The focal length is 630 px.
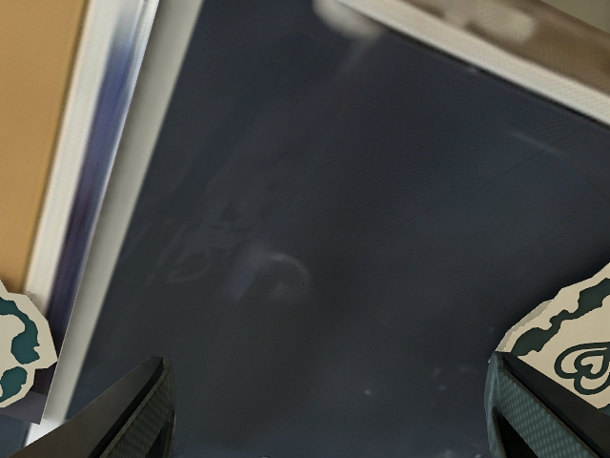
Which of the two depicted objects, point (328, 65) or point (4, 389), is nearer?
point (328, 65)

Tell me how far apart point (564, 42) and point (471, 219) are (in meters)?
0.05

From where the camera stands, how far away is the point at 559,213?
16.9 centimetres

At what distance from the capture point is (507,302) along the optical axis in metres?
0.18

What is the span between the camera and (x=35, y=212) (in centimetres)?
16.5

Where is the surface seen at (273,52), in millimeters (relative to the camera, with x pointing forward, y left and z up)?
(150, 8, 42)

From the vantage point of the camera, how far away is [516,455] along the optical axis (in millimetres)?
125

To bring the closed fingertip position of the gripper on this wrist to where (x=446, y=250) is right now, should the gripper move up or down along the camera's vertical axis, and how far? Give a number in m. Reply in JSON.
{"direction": "up", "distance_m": 0.028}

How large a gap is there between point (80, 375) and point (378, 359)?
91 mm

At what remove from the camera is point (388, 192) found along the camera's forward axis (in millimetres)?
166

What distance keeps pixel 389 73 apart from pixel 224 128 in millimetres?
43

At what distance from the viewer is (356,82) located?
0.503ft

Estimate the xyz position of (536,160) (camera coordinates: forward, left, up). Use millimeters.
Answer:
(162, -59, 18)

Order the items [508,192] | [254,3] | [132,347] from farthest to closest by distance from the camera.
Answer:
[132,347], [508,192], [254,3]

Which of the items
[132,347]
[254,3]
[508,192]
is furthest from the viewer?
[132,347]

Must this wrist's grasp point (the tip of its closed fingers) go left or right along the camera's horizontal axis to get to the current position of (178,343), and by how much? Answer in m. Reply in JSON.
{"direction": "left", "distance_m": 0.044}

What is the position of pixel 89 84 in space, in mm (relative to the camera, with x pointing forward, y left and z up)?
(151, 51, 34)

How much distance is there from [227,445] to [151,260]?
71 millimetres

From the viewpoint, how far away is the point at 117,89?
0.15 m

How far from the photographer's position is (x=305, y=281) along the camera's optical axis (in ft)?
0.58

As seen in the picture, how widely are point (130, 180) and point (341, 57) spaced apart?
6.3 centimetres

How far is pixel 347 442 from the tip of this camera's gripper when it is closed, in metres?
0.08

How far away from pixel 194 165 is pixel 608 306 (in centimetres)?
12.0

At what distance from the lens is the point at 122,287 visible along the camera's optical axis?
0.18 meters

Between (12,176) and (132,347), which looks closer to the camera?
(12,176)

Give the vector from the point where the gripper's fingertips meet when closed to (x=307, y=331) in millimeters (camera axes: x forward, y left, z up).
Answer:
(48, 6, 4)
